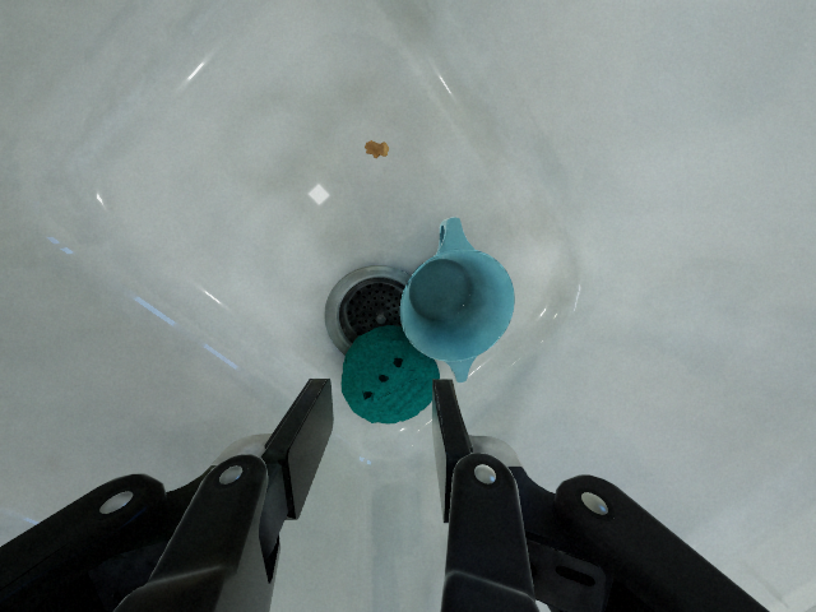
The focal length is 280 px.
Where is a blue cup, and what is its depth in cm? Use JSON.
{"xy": [467, 292], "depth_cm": 28.6}
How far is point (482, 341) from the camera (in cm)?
24.9
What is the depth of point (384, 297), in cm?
30.4
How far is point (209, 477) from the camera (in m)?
0.056
